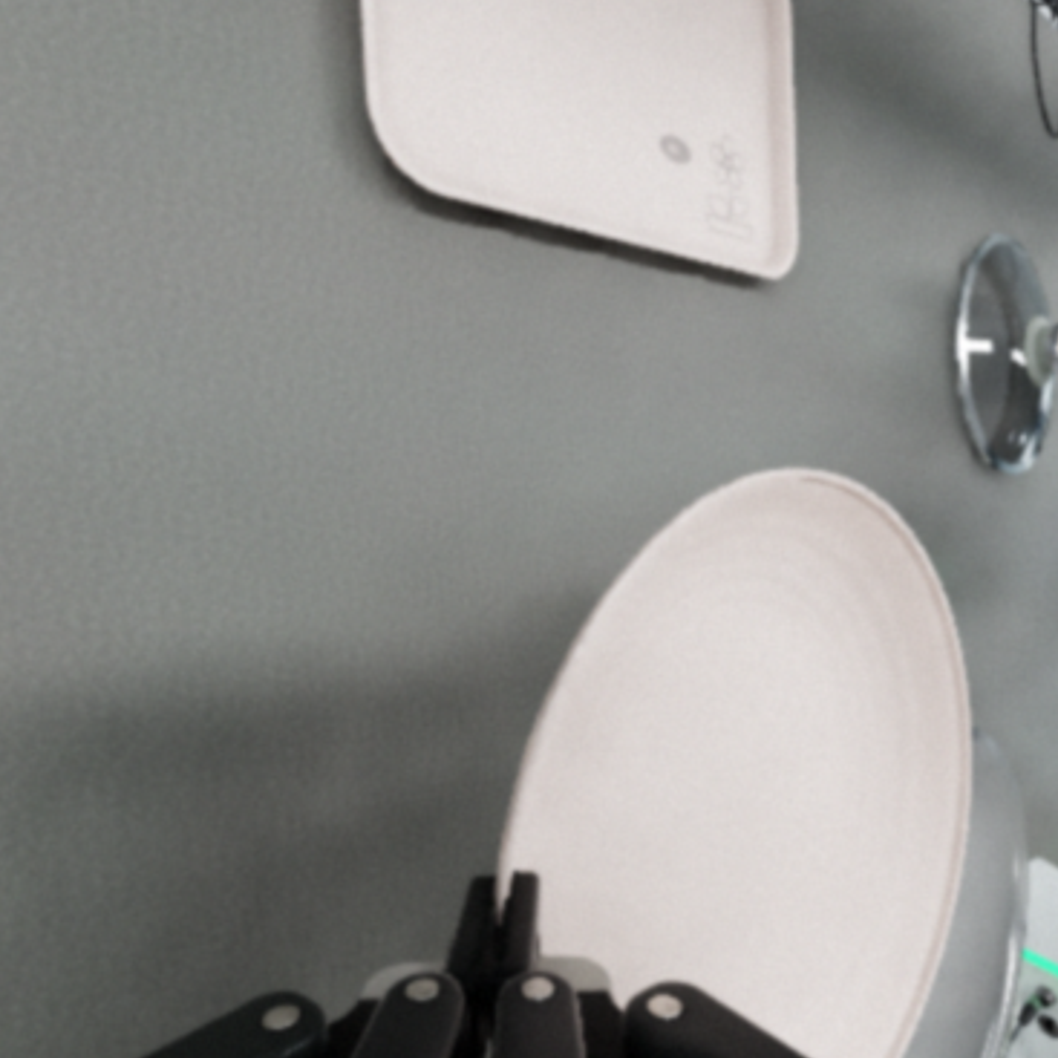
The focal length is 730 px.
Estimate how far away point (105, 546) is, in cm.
26.4
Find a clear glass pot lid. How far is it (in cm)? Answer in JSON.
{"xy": [1013, 321], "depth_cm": 70.7}
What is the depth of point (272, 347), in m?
0.300
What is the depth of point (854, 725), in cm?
26.1
